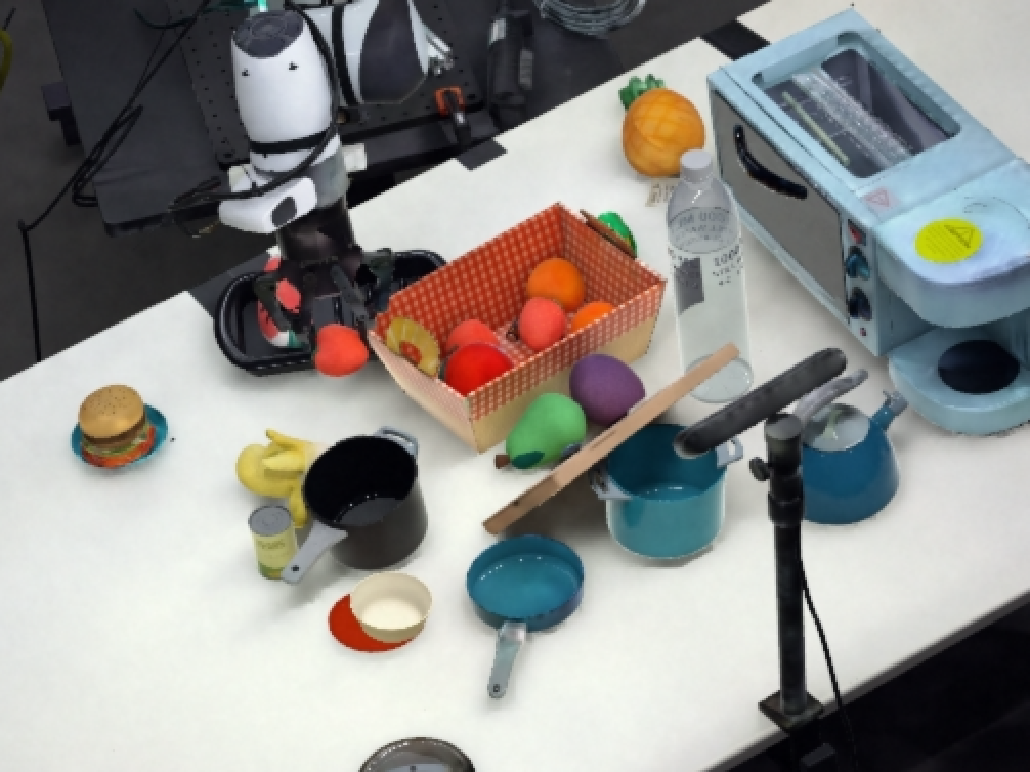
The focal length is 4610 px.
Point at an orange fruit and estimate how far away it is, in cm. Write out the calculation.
Position in the image: (555, 273)
Opposite edges: (530, 274), (583, 292)
Size in the image = sqrt((583 - 530)^2 + (292 - 274)^2) = 56 px
Physical size: about 5.7 cm
Depth = focal length * physical size / size in the image = 4610 * 5.7 / 56 = 469.2 cm
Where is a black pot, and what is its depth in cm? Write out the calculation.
Position in the image: (353, 515)
Opposite edges: (337, 442), (360, 571)
Size in the image = sqrt((360 - 337)^2 + (571 - 442)^2) = 131 px
Physical size: about 13.0 cm
Depth = focal length * physical size / size in the image = 4610 * 13.0 / 131 = 457.5 cm
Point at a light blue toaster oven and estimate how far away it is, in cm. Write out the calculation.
Position in the image: (926, 299)
Opposite edges: (816, 296), (992, 133)
Size in the image = sqrt((992 - 816)^2 + (296 - 133)^2) = 240 px
Physical size: about 25.0 cm
Depth = focal length * physical size / size in the image = 4610 * 25.0 / 240 = 480.2 cm
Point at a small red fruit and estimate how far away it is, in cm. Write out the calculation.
Position in the image: (334, 351)
Opposite edges: (315, 347), (368, 355)
Size in the image = sqrt((368 - 315)^2 + (355 - 347)^2) = 54 px
Physical size: about 5.2 cm
Depth = focal length * physical size / size in the image = 4610 * 5.2 / 54 = 443.9 cm
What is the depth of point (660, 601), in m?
4.460
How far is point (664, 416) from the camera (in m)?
4.656
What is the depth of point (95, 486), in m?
4.685
